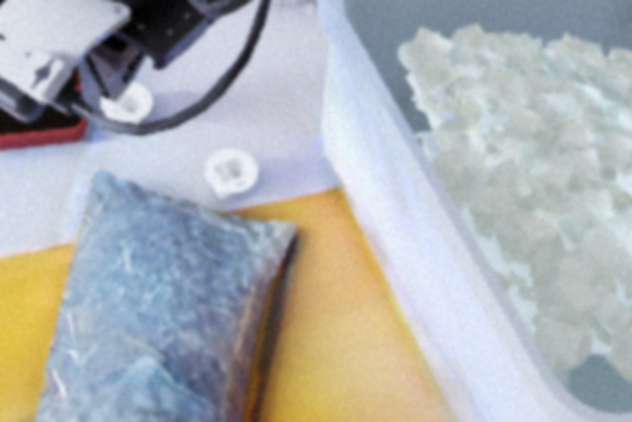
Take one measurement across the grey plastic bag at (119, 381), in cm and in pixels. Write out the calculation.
Real size ≈ 10.8 cm
Edges: (46, 362), (242, 413)
Size in pixels = sqrt((242 - 46)^2 + (413 - 362)^2) = 203 px
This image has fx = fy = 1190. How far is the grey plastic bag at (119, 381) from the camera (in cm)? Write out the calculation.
Depth = focal length * real size / size in pixels = 1190 * 10.8 / 203 = 63.3 cm
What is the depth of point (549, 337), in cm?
58.3
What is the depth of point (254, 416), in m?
0.648
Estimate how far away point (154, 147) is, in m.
0.749
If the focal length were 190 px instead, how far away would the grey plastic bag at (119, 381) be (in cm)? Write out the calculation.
Depth = focal length * real size / size in pixels = 190 * 10.8 / 203 = 10.1 cm
